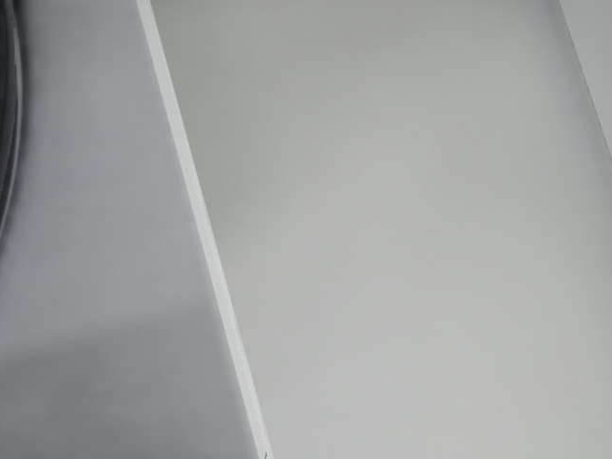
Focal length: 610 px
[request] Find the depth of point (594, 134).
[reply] 1055 mm
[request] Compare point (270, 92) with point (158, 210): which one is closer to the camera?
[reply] point (158, 210)
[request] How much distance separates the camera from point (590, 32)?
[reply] 995 mm
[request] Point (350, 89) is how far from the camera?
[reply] 998 mm
